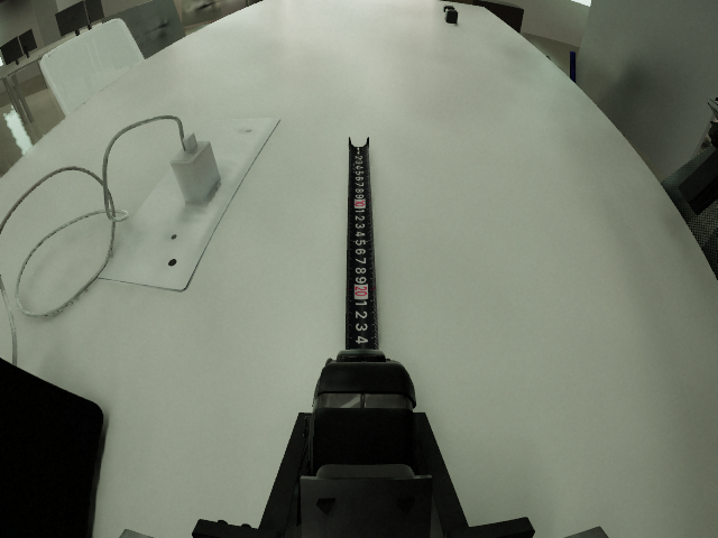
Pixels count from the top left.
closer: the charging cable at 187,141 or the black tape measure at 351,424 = the black tape measure
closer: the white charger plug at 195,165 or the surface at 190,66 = the white charger plug at 195,165
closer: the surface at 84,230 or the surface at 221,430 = the surface at 221,430
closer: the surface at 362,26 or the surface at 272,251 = the surface at 272,251
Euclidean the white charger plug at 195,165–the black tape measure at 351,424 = 0.29 metres
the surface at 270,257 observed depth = 0.29 metres
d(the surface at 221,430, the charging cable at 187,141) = 0.26 metres
